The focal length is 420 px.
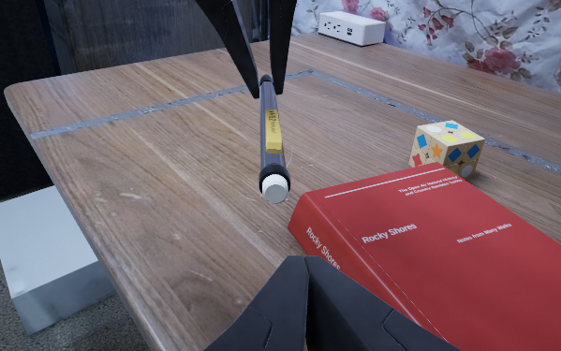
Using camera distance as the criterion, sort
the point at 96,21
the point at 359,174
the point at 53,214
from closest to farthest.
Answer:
the point at 359,174 → the point at 53,214 → the point at 96,21

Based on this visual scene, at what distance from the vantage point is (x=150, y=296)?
0.309 m

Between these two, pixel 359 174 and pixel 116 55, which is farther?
pixel 116 55

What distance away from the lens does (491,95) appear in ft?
2.255

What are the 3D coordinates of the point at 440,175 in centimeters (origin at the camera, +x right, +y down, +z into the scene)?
(15.0, 0.0, 39.6)

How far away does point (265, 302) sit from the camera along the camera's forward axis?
0.249ft

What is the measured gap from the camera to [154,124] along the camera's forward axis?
1.823 feet

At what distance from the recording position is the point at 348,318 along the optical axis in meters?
0.071

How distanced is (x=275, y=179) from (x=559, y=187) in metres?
0.448

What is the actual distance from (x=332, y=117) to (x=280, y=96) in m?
0.103

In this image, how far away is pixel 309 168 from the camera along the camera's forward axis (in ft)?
1.551

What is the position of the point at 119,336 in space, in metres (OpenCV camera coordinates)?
(-0.487, 0.487, 1.261)

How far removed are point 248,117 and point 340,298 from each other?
51.7 centimetres

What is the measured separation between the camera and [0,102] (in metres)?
1.641

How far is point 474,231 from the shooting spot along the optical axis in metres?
0.327

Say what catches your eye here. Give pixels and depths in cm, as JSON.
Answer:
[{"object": "white socket box", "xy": [366, 35], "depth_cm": 89.7}, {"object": "mechanical pencil", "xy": [279, 179], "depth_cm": 12.5}]

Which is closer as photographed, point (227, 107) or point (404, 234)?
point (404, 234)

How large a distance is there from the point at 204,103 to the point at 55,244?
1.005 meters
